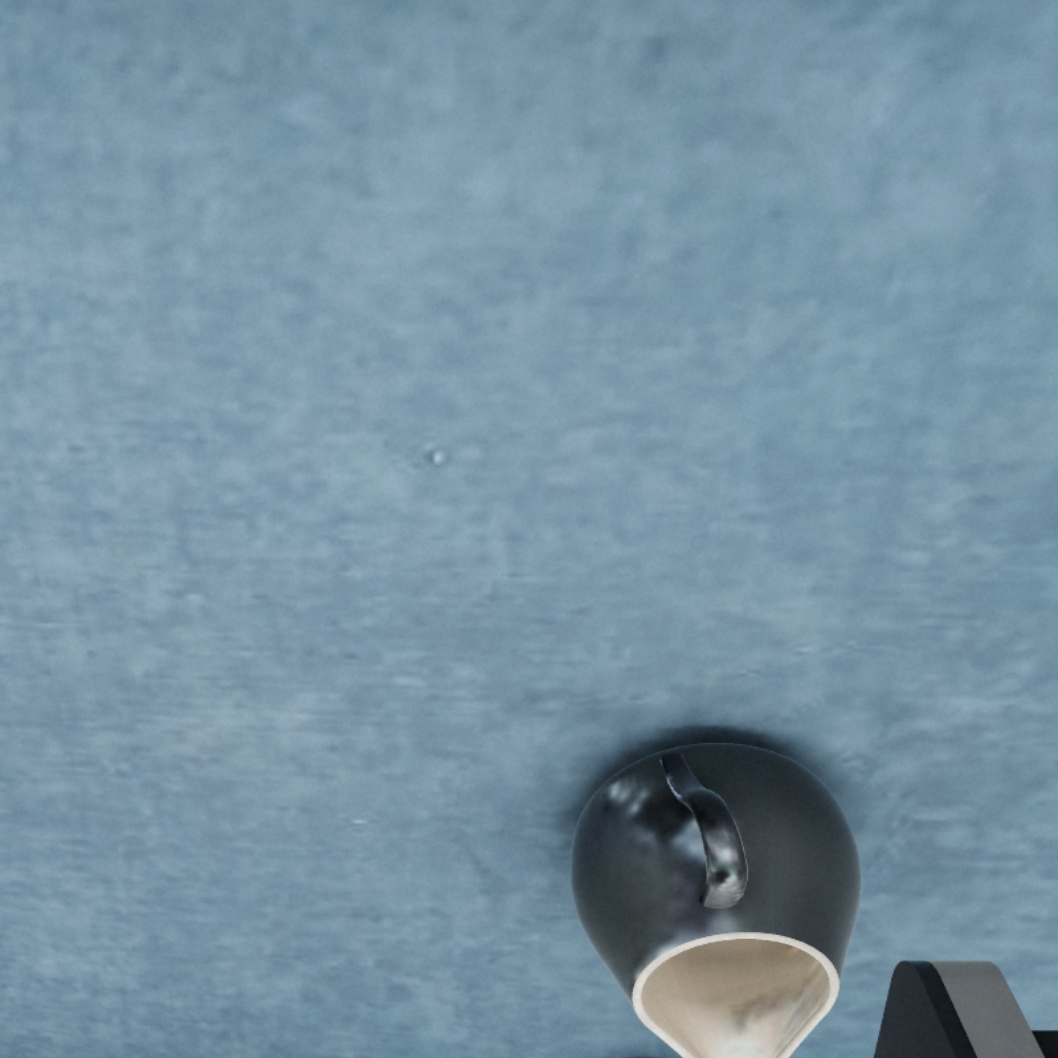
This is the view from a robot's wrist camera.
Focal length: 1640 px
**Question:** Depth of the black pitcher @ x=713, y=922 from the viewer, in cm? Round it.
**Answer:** 48

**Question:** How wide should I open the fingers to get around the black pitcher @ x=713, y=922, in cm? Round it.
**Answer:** 9

